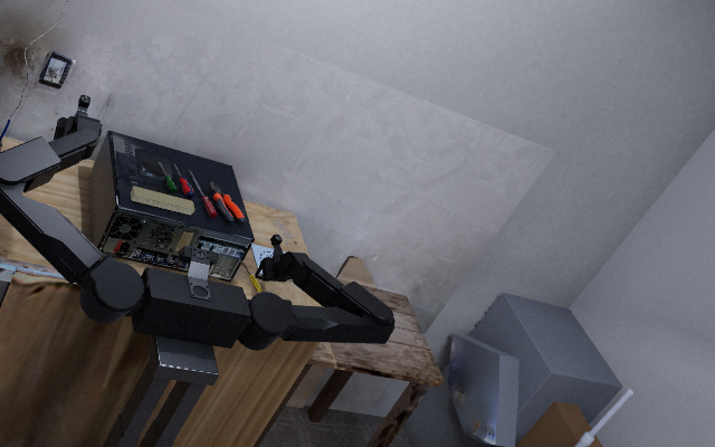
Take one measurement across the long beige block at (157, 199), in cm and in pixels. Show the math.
Physical size ≈ 18.5 cm
Opposite edges: (130, 192), (194, 209)
Size in the image = sqrt((194 - 130)^2 + (209 - 192)^2) = 66 px
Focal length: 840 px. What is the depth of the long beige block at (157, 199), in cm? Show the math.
Distance = focal length * physical size / size in the image = 840 * 18.5 / 66 = 235.5 cm
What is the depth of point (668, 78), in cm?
329.5
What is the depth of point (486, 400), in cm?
350.8
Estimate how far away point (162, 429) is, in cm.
213.5
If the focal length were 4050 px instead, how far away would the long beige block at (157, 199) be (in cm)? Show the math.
Distance = focal length * physical size / size in the image = 4050 * 18.5 / 66 = 1135.2 cm
